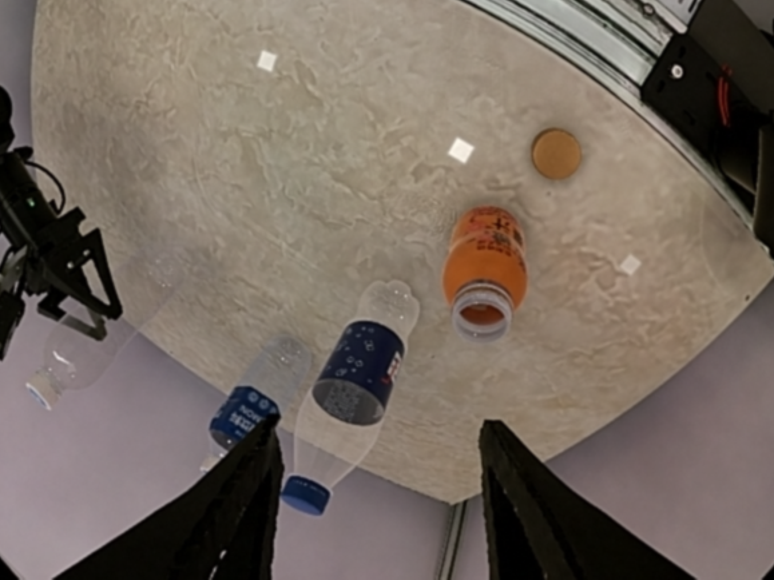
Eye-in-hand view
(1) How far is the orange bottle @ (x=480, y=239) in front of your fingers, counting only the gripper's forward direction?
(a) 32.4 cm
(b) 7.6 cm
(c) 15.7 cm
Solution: (c)
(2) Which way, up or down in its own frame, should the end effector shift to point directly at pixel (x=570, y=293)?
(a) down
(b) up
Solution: (a)
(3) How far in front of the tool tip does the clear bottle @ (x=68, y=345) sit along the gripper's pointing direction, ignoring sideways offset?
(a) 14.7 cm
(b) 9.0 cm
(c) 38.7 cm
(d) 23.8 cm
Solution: (b)
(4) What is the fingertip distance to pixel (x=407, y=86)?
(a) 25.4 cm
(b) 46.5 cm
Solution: (a)
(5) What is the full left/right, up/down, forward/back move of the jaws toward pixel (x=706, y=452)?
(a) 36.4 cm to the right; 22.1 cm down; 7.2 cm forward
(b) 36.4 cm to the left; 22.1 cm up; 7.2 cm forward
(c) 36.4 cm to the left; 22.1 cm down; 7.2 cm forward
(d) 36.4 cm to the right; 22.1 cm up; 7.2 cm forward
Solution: (a)
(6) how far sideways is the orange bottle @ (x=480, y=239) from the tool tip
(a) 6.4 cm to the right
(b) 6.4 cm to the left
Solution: (a)
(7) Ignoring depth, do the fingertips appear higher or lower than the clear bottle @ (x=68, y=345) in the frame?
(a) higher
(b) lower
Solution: (b)
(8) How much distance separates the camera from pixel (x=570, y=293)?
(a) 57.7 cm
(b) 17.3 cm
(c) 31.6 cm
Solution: (c)
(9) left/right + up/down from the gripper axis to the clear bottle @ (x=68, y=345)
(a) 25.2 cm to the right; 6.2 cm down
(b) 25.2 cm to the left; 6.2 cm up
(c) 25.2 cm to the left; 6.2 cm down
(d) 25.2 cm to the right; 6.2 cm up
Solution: (c)
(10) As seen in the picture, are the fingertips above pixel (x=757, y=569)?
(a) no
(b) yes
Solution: (b)
